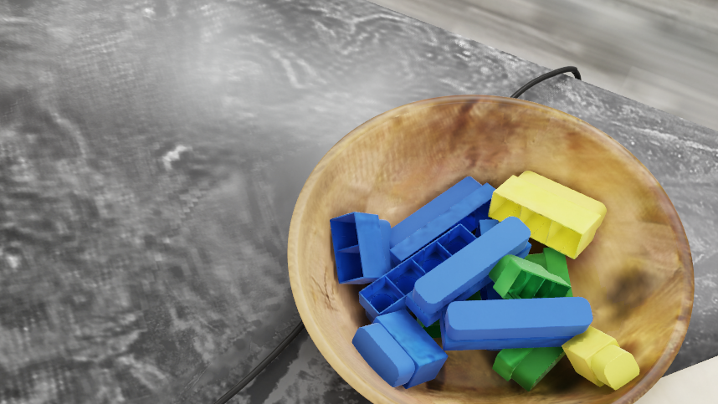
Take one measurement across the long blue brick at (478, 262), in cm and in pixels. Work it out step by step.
Physical span ≈ 13.2 cm
Opposite edges: (411, 311), (528, 227)
Apparent span = √((528 − 411)² + (311 − 227)²) = 144 px
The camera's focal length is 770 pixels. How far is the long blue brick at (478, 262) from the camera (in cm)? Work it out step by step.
Depth = focal length × physical span / apparent span = 770 × 13.2 / 144 = 70.6 cm
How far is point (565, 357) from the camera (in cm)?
71.3
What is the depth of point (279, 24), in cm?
94.4
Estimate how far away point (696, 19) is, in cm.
222.6
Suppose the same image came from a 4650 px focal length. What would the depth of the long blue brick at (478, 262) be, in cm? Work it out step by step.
Depth = focal length × physical span / apparent span = 4650 × 13.2 / 144 = 426.2 cm
